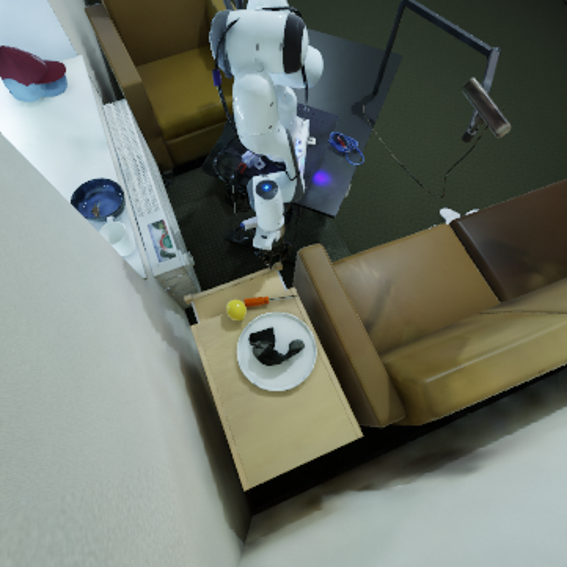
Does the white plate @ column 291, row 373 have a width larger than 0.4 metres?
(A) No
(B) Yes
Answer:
A
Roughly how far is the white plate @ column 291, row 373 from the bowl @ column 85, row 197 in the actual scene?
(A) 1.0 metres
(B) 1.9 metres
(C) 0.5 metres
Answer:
A
